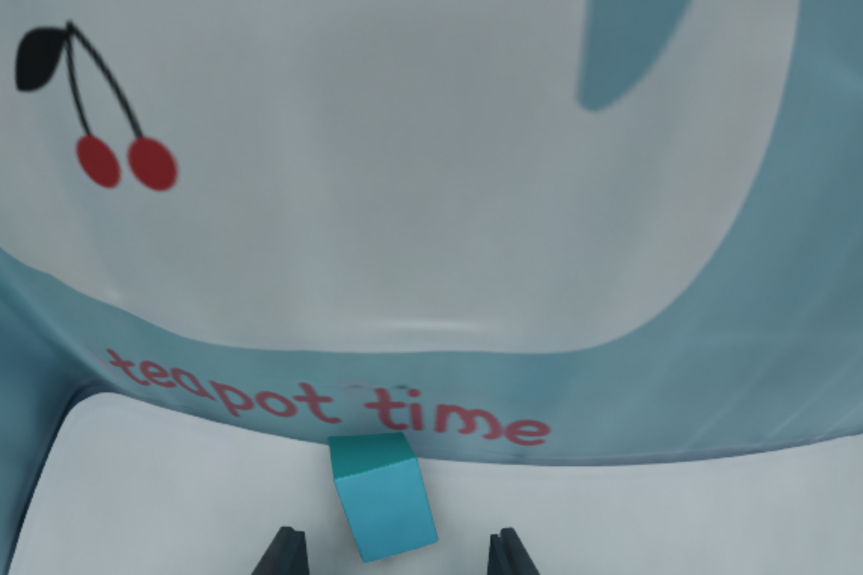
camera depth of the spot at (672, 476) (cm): 15
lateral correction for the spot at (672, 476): right
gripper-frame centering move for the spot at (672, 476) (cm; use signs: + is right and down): 12, 1
